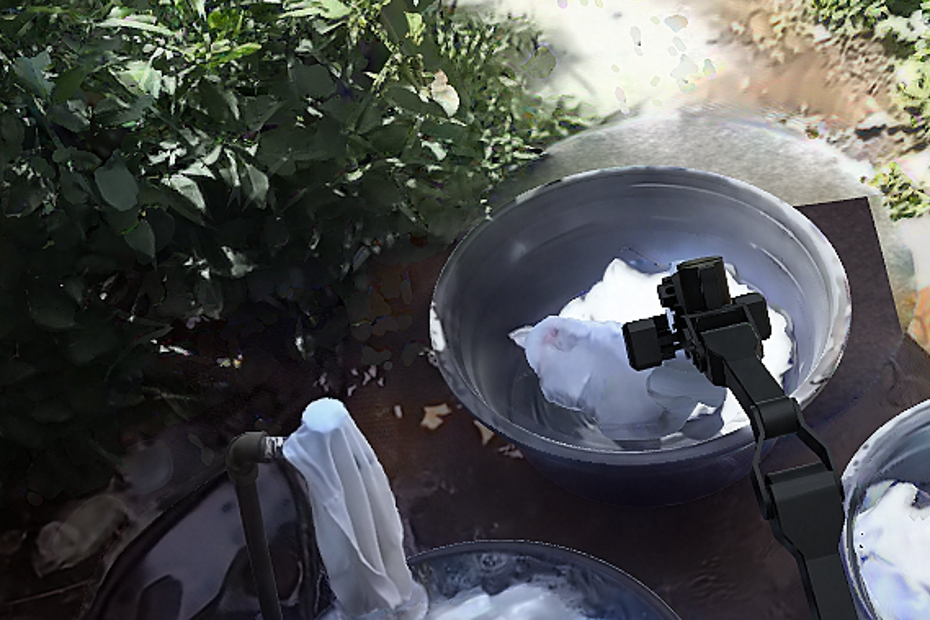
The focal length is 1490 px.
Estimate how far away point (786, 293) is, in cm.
211.5
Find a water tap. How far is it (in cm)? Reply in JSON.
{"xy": [237, 450], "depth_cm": 143.4}
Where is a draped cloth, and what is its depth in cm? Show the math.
Pixel: (373, 534)
Edge pixels: (312, 520), (392, 492)
Size in the image = √((392 − 312)² + (520 − 492)²) = 85 px
Physical size ≈ 9.0 cm
Depth = focal length × physical size / size in the image = 1490 × 9.0 / 85 = 157.8 cm
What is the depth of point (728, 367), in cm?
167.0
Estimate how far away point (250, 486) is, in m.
1.480
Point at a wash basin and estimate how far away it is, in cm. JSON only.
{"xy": [505, 566], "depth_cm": 174.0}
